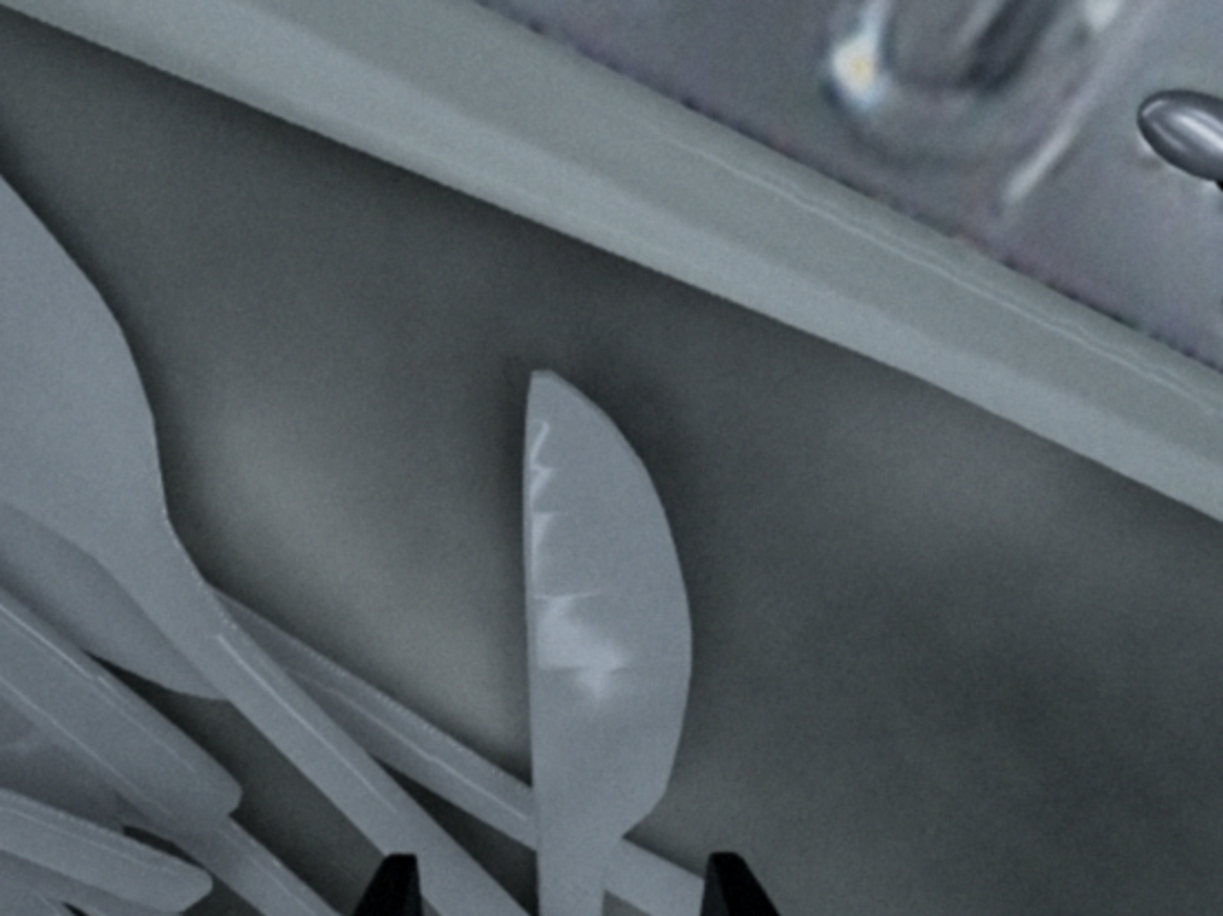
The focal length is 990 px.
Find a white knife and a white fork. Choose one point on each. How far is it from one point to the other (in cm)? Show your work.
White knife: pixel (608, 700), depth ≈ 12.2 cm
White fork: pixel (173, 800), depth ≈ 13.0 cm
Gap in the image plane ≈ 5.8 cm
Depth gap = 13.0 - 12.2 = 0.8 cm
Straight-line distance = sqrt(gap in the image plane^2 + depth gap^2) = sqrt(5.8^2 + 0.8^2) = 5.9 cm
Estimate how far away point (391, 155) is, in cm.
7.4
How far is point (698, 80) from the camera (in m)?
0.072
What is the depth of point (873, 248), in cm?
7.7
